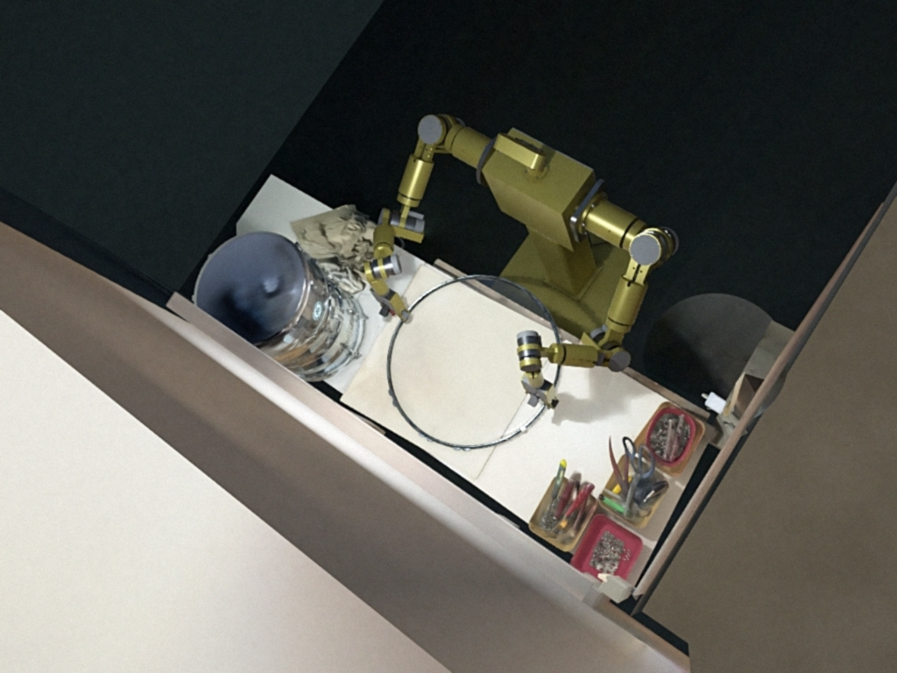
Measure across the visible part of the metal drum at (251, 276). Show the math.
Real span ≈ 41.3 cm
Edges: (214, 251), (321, 325)
Span in the image = √((321 − 214)² + (325 − 251)²) = 130 px
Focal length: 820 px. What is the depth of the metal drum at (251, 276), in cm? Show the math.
Distance = focal length × real span / span in the image = 820 × 41.3 / 130 = 260.5 cm
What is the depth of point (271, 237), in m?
2.547
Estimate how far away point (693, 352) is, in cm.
276.0
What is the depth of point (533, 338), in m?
2.283
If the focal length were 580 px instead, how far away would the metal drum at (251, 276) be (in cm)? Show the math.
Distance = focal length × real span / span in the image = 580 × 41.3 / 130 = 184.3 cm
